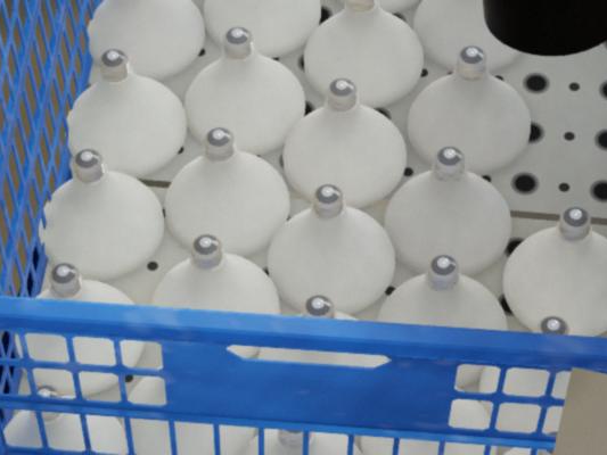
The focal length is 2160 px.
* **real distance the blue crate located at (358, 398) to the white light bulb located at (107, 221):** 0.45 m
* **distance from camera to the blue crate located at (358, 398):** 1.67 m
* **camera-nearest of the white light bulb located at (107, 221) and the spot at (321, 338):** the spot at (321, 338)
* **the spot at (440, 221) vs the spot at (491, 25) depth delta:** 0.71 m
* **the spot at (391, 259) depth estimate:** 2.03 m
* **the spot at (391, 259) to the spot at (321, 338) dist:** 0.48 m
